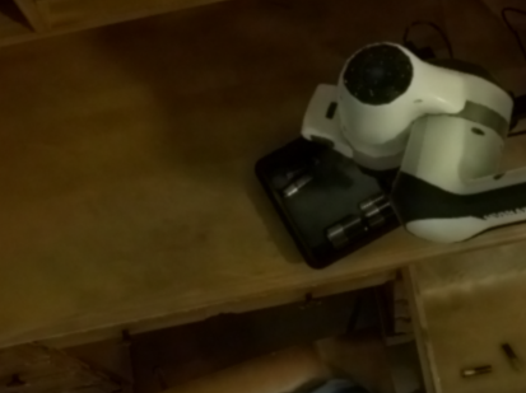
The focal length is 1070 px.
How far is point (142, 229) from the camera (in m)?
1.49
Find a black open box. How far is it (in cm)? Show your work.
Pixel: (347, 188)
Edge pixels: (294, 140), (357, 250)
Apparent size = √((357 - 294)² + (250 - 140)²) = 127 px
True size ≈ 17.5 cm
Distance from the camera = focal length · true size / apparent size = 1070 · 17.5 / 127 = 147.4 cm
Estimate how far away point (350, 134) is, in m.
1.15
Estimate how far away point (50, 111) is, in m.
1.56
